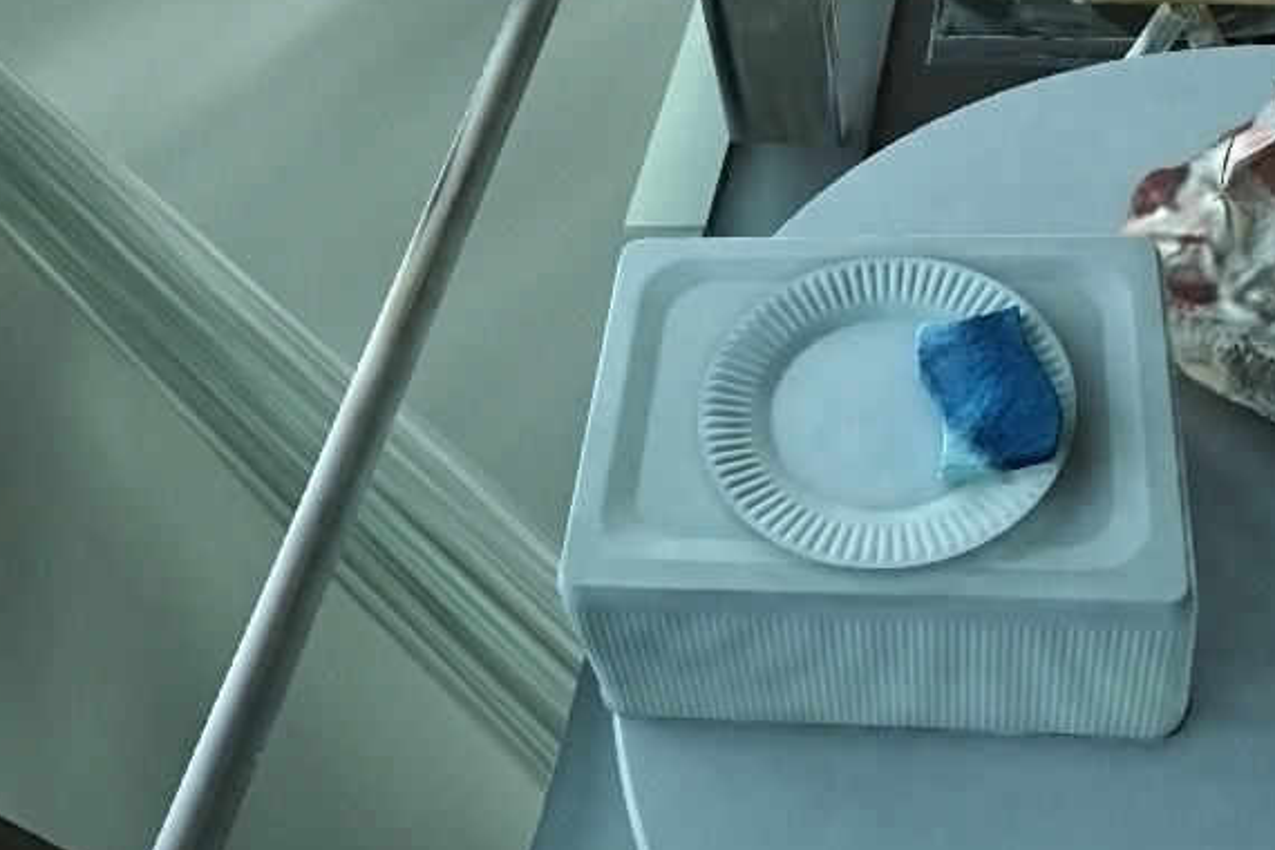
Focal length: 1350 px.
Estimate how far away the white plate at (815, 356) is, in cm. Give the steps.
Physical span ≈ 22.4 cm
Opposite edges: (697, 412), (1075, 412)
Span in the image = 1075 - 697 = 378 px
Distance = focal length * physical span / span in the image = 1350 * 22.4 / 378 = 80.0 cm
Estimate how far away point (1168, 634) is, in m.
0.738
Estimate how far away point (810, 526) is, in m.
0.768
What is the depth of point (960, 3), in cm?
178.0
